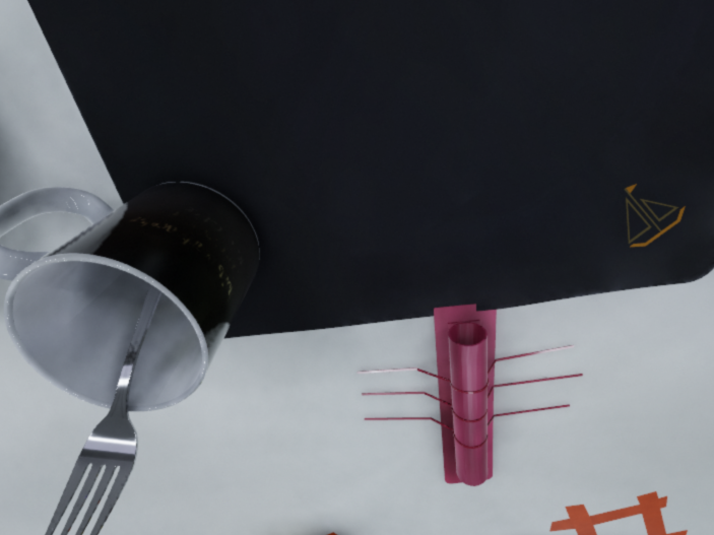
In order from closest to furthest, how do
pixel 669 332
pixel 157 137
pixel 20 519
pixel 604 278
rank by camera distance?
pixel 157 137, pixel 604 278, pixel 669 332, pixel 20 519

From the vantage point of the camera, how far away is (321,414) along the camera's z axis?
0.36 m

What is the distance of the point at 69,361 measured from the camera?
0.713 feet

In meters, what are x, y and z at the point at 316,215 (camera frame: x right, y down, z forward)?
(-0.025, -0.033, 0.269)

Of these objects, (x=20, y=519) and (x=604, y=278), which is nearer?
(x=604, y=278)

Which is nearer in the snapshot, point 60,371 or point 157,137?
point 60,371

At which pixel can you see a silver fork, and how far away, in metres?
[120, 440], 0.209 metres

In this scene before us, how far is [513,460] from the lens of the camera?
0.38 metres

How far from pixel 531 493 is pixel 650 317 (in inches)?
8.38

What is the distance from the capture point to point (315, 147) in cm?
24.8

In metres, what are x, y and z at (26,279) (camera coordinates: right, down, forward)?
(-0.139, 0.005, 0.185)

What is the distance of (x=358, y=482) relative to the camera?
15.94 inches

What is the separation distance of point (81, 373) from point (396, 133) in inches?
8.18

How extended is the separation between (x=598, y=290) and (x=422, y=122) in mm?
168

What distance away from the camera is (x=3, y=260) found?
7.58 inches

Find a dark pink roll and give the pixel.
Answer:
(459,335)

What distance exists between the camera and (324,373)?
13.29 inches

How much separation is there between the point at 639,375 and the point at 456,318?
6.16 inches

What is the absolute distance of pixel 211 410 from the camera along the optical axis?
364 mm
